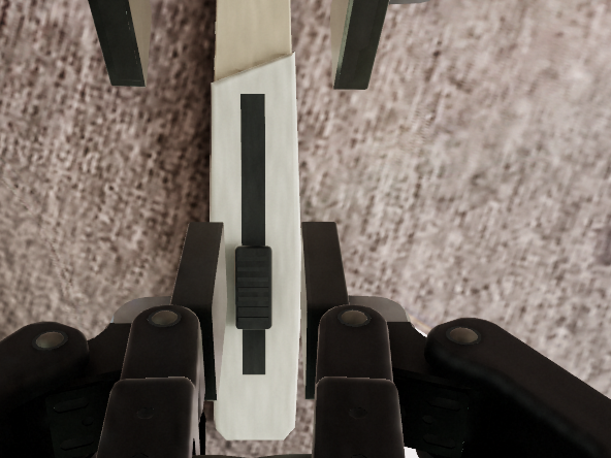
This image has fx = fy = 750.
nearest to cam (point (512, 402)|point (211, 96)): point (512, 402)
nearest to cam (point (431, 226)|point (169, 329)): point (169, 329)
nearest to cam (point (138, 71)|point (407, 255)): point (138, 71)
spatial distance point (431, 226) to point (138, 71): 4in
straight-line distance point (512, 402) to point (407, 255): 5in
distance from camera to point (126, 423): 4in
